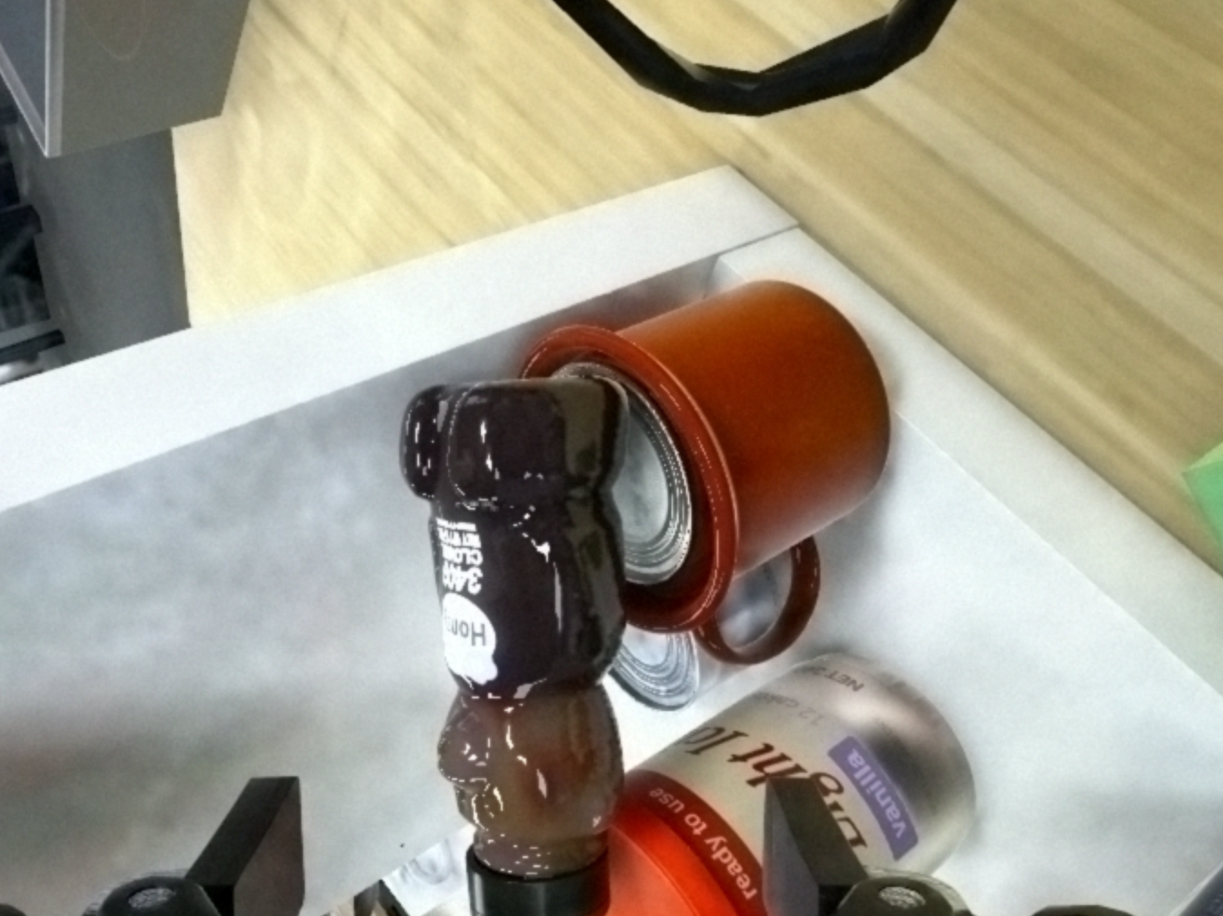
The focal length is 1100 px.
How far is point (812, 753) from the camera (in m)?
0.331
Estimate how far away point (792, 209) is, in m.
0.371
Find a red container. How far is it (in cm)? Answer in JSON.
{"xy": [763, 352], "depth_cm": 29.9}
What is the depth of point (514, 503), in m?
0.267
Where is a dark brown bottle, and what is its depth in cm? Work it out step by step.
Location: (550, 508)
Endpoints: (514, 379), (514, 877)
Size in the image = 877 - 379 = 498 px
Real size: about 13.1 cm
Distance from the camera = focal length * real size / size in the image = 1100 * 13.1 / 498 = 28.9 cm
